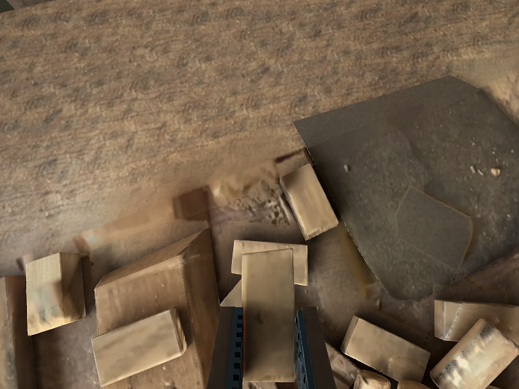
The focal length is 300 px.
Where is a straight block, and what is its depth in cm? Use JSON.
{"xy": [278, 335], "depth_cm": 12.6}
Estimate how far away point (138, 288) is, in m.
0.180
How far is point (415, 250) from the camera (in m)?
0.204
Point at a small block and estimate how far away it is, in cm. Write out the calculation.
Position in the image: (64, 271)
Edge pixels: (50, 254), (57, 326)
Span in the image = sqrt((57 - 50)^2 + (326 - 254)^2) = 72 px
Actual span ≈ 4.1 cm
Depth = focal length * actual span / span in the image = 300 * 4.1 / 72 = 17.1 cm
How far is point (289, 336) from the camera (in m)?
0.126
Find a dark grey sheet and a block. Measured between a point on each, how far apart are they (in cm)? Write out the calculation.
Dark grey sheet: at (437, 163), depth ≈ 21.9 cm
Block: at (386, 347), depth ≈ 18.1 cm
Offset across the image ≈ 12.5 cm
Depth offset = 21.9 - 18.1 = 3.8 cm
Total distance = sqrt(offset across the image^2 + depth offset^2) = sqrt(12.5^2 + 3.8^2) = 13.1 cm
